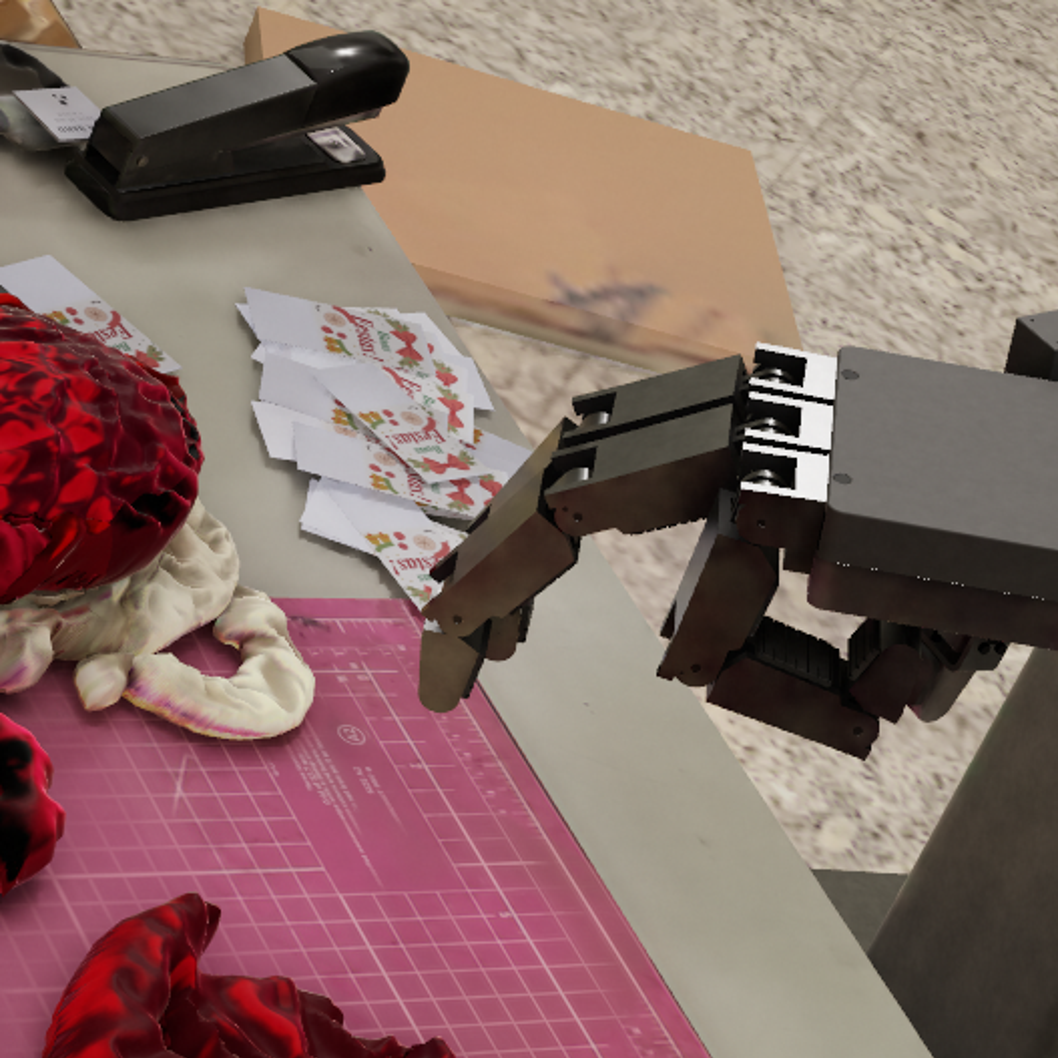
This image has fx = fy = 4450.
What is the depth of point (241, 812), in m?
1.491
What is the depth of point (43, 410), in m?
1.497
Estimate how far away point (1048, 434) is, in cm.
130.2
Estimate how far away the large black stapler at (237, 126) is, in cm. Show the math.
Physical size ≈ 5.4 cm
Edge pixels: (229, 70), (250, 202)
Size in pixels = sqrt((250 - 229)^2 + (202 - 70)^2) = 134 px
Distance = focal length * physical size / size in pixels = 4450 * 5.4 / 134 = 179.3 cm
